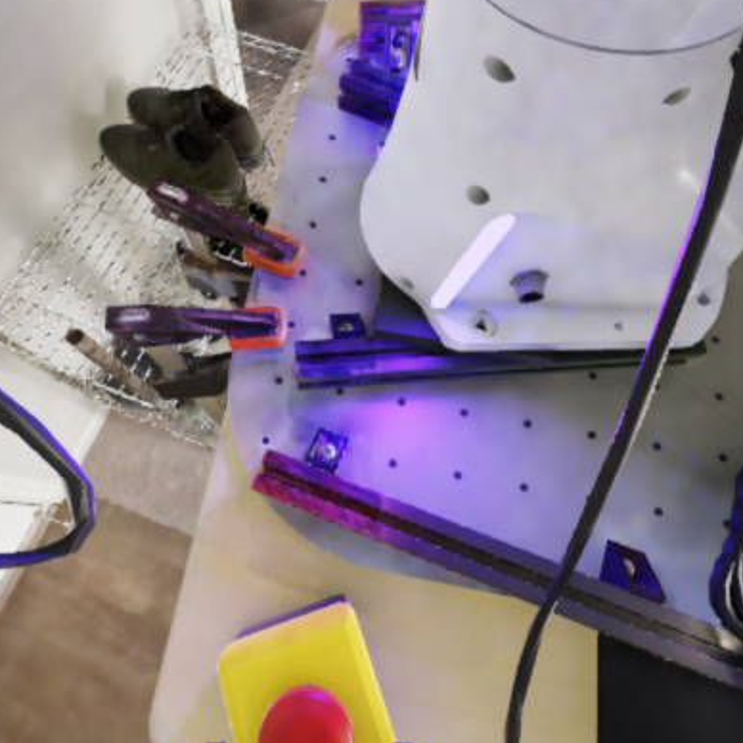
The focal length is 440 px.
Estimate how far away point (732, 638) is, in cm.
22.3
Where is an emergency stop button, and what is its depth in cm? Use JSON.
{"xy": [336, 720], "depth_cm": 16.8}
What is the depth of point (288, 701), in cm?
17.1
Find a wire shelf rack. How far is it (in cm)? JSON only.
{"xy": [161, 405], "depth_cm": 76.9}
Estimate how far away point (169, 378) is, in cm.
34.1
